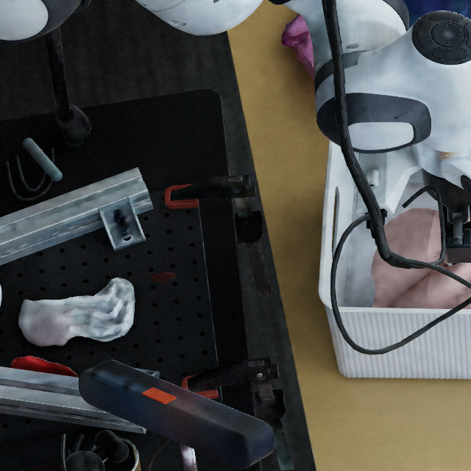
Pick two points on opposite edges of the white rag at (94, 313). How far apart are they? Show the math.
True size ≈ 13.1 cm
Opposite edges: (22, 331), (134, 304)
Size in the image = √((134 - 22)² + (331 - 304)²) = 115 px
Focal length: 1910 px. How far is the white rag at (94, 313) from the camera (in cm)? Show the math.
Distance from the camera = focal length · true size / size in the image = 1910 · 13.1 / 115 = 217.6 cm
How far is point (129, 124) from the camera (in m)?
2.374
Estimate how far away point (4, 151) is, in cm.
236.6
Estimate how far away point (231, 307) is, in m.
2.206
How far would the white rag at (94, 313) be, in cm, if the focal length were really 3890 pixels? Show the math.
Distance from the camera = focal length · true size / size in the image = 3890 · 13.1 / 115 = 443.1 cm
